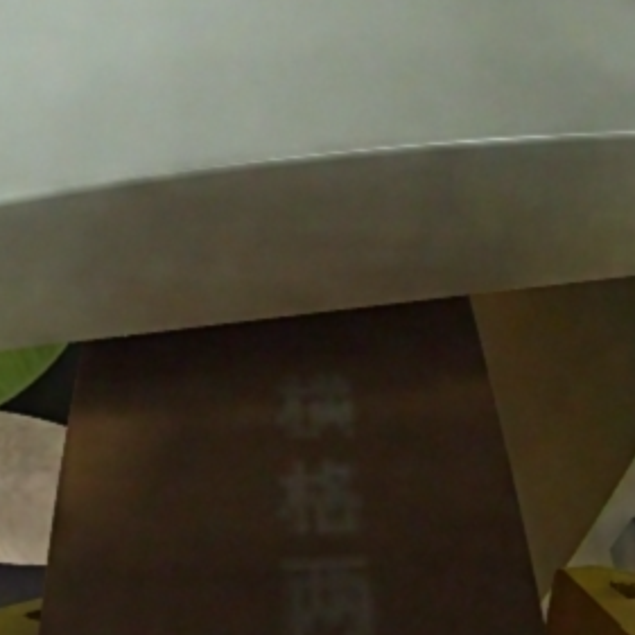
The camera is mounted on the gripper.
the point at (177, 446) camera distance = 0.064 metres
Euclidean the point at (297, 12)–the point at (441, 448) = 0.040 metres
camera range to the point at (425, 507) = 0.061 metres
farther from lens, the point at (595, 312) or the point at (455, 416) = the point at (595, 312)
